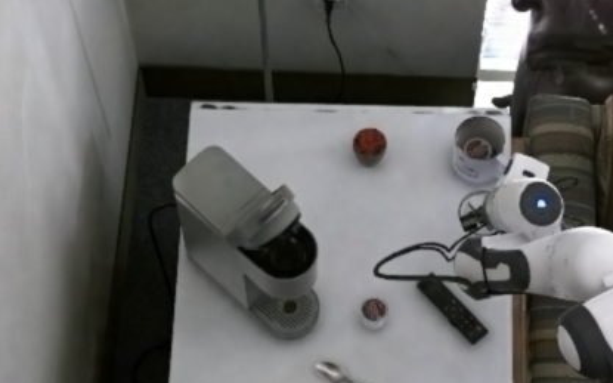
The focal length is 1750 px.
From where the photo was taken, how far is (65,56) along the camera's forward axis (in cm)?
308.4

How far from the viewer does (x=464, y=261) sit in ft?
8.98

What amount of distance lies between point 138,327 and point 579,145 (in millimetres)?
1100

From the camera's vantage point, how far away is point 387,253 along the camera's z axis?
314.6 cm

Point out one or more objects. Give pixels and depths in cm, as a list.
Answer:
- grey coffee machine (228, 243): 285.1 cm
- black remote control (433, 287): 309.9 cm

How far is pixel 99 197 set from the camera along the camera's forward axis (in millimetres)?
3513

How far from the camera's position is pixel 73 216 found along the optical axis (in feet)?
10.60

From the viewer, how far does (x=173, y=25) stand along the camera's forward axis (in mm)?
3781

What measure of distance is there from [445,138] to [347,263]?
1.020 feet

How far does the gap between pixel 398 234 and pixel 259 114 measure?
354 mm

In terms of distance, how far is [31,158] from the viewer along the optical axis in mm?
2838

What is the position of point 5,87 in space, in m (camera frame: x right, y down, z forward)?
(-0.448, -0.153, 2.622)

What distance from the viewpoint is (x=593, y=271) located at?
2.42 m

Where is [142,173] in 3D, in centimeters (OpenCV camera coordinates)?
(-37.1, -4.0, 398.4)
